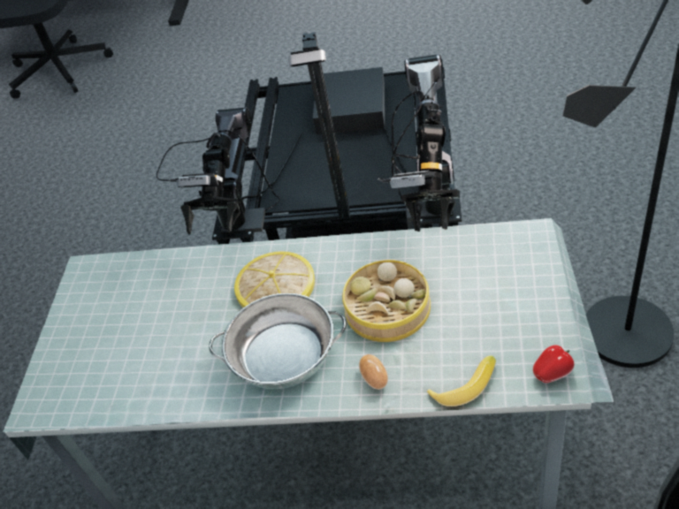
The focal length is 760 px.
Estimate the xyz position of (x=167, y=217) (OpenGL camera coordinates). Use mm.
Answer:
(-789, 168, -3500)

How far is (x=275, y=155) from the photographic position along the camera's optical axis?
8.204 feet

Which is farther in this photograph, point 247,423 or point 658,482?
point 658,482

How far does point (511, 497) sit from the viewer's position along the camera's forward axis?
2.343 metres

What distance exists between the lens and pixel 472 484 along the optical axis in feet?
7.846

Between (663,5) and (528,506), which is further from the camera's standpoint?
(528,506)

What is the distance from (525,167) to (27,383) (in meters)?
2.263

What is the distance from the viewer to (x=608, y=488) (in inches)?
91.26

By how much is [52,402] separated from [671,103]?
1.760 meters

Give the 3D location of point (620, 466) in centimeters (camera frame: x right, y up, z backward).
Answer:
(86.9, -65.5, -236.1)

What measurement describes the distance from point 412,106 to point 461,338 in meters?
0.999

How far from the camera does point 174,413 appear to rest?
1.838 metres

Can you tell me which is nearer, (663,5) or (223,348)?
(663,5)

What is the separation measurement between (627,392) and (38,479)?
202.6 cm

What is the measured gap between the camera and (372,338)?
6.196ft

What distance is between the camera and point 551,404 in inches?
67.00

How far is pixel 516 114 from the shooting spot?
3637mm
